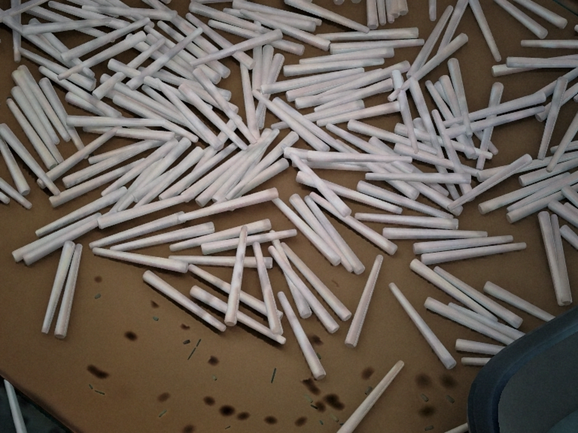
**In the actual world, the white tapered stick near 436,177 is how far from pixel 186,137 in cm?**
About 12.9 cm

**In this image, is pixel 259,272 over 130 cm away from the camera? Return a boolean.**
False

**Looking at this photo, what's the depth of the white tapered stick near 436,177 in cm?**
About 97.0 cm

**Compute the depth of pixel 387,62 in camera coordinates. (in cm)**
About 101.6 cm

**Along the viewing direction, how far away is pixel 120,208 in cm?**
About 96.6 cm

**depth from camera for pixel 421,187
(in cm)**
About 97.2 cm

**So how far away from us is pixel 186,137 in this picture in cm?**
About 98.1 cm

